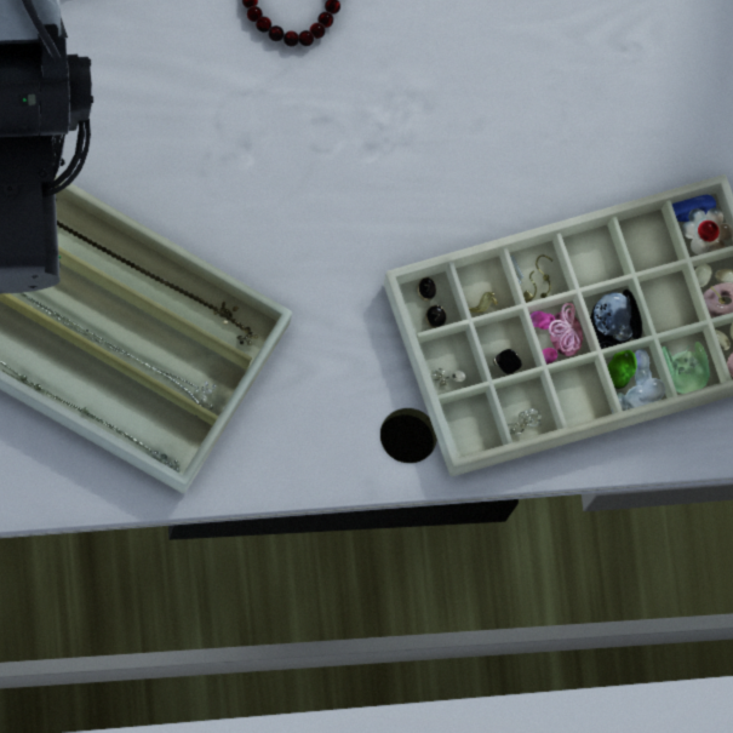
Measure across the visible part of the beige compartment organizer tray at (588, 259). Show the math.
True size ≈ 13.9 cm
Edge pixels: (558, 221), (618, 428)
Size in pixels = √((618 - 558)² + (428 - 221)²) = 216 px
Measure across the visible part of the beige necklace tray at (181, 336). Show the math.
True size ≈ 13.7 cm
Edge pixels: (28, 405), (136, 220)
Size in pixels = √((136 - 28)² + (405 - 220)²) = 214 px
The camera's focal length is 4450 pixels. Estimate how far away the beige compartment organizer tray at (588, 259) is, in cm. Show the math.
Distance from the camera = focal length × true size / size in pixels = 4450 × 13.9 / 216 = 286.4 cm
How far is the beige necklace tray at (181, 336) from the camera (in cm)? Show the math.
Distance from the camera = focal length × true size / size in pixels = 4450 × 13.7 / 214 = 284.9 cm
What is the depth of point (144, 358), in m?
2.817
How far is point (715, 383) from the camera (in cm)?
285.1
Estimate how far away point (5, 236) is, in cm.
256.3
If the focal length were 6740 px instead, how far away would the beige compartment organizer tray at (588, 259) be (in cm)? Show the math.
Distance from the camera = focal length × true size / size in pixels = 6740 × 13.9 / 216 = 433.7 cm
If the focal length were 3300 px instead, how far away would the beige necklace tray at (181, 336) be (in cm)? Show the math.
Distance from the camera = focal length × true size / size in pixels = 3300 × 13.7 / 214 = 211.3 cm
